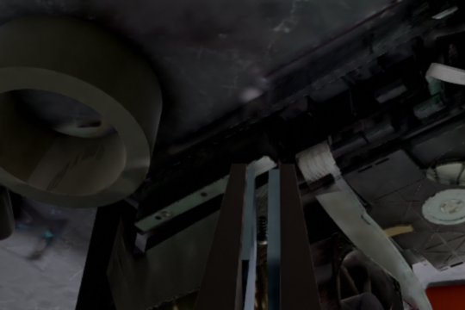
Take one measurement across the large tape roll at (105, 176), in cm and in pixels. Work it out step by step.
True size: about 12.6 cm
Edges: (80, 20), (80, 208)
Size in the image = 208 - 20 = 188 px
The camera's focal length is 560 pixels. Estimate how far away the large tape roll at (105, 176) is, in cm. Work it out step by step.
Distance from the camera = focal length * true size / size in the image = 560 * 12.6 / 188 = 37.5 cm
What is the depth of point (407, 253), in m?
0.395
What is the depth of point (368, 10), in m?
0.330
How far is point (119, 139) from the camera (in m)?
0.398
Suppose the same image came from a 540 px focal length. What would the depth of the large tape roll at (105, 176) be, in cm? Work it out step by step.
Distance from the camera = focal length * true size / size in the image = 540 * 12.6 / 188 = 36.2 cm
